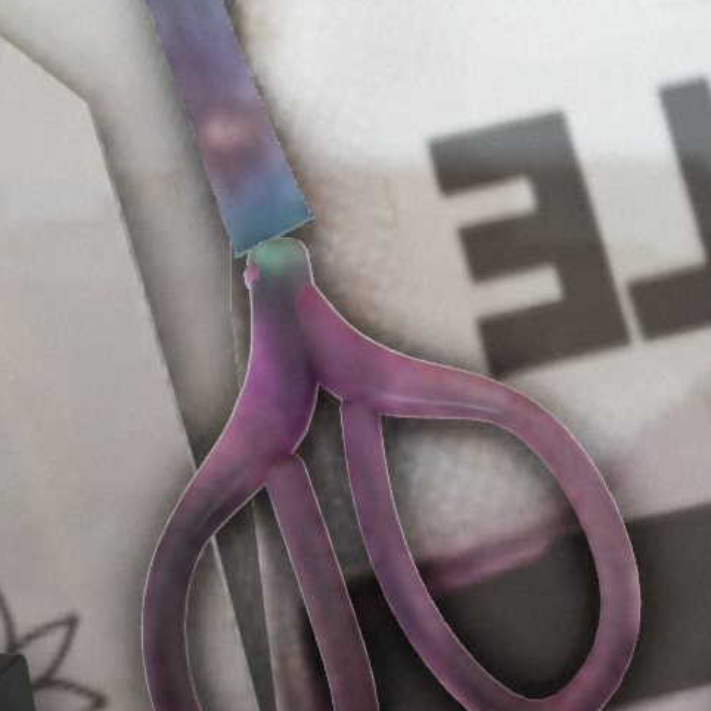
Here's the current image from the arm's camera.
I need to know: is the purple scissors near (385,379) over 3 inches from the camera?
Yes
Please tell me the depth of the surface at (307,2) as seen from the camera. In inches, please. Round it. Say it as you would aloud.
Six inches
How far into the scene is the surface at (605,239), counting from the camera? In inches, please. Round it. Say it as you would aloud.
Five inches
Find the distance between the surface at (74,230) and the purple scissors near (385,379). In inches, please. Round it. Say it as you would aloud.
Two inches
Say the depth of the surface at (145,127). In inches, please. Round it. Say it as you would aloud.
Six inches
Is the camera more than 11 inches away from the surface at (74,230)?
No
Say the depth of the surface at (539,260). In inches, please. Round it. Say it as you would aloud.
Five inches
